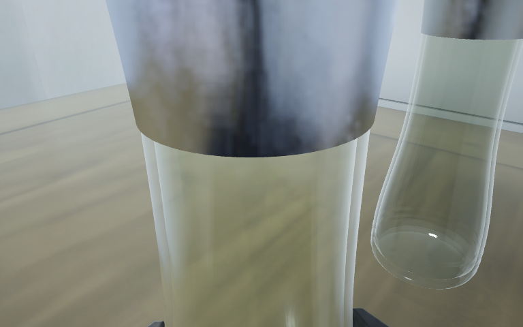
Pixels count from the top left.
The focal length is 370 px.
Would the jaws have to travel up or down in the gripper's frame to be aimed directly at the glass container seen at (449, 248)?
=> down
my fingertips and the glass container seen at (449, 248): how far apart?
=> 4.6 in
